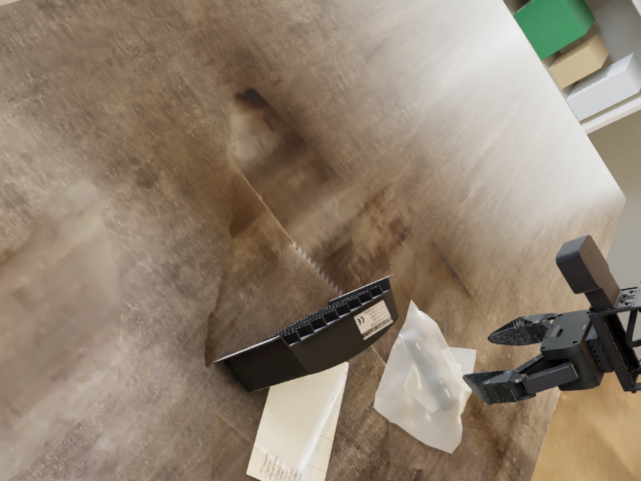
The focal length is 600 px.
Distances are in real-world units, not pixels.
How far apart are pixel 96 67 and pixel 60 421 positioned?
36.3 centimetres

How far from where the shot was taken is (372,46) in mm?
987

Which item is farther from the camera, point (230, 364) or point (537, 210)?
point (537, 210)

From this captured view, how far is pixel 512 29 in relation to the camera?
54.00 inches

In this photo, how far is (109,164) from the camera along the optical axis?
612 millimetres

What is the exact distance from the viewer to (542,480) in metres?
2.417

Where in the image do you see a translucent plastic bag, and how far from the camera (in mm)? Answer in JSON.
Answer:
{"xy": [413, 377], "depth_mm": 783}

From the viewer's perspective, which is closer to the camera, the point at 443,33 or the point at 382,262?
the point at 382,262

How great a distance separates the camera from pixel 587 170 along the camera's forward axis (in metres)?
1.389

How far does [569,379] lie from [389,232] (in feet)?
1.049

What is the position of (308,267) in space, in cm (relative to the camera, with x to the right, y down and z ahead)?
(-1.4, 3.4, 74.1)

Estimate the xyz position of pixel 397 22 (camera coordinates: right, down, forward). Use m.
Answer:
(0.136, -0.387, 1.060)

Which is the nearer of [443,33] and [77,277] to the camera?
[77,277]

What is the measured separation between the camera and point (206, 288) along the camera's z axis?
0.638 meters

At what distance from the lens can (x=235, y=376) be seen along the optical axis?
2.055ft

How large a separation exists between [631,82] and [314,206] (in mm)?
2033

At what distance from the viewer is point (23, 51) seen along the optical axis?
1.941 ft

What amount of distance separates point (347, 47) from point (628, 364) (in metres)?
0.602
